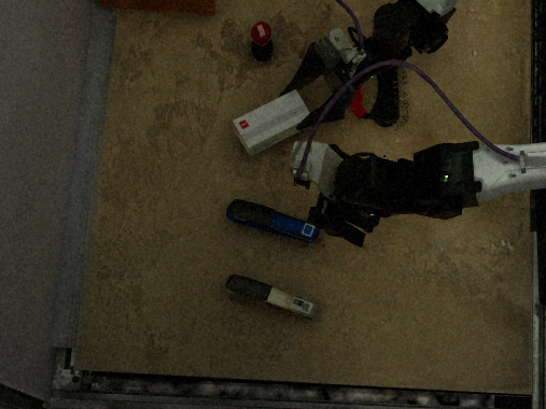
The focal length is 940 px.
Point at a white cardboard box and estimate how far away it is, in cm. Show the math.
Pixel: (253, 127)
Edges: (239, 139), (305, 106)
Apparent span = sqrt((305 - 239)^2 + (139 - 106)^2) = 74 px
Physical span: about 11.7 cm
Depth = focal length * physical span / apparent span = 940 * 11.7 / 74 = 148.6 cm
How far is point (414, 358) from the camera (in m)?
1.478
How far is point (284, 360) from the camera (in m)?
1.456
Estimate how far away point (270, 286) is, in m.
1.427
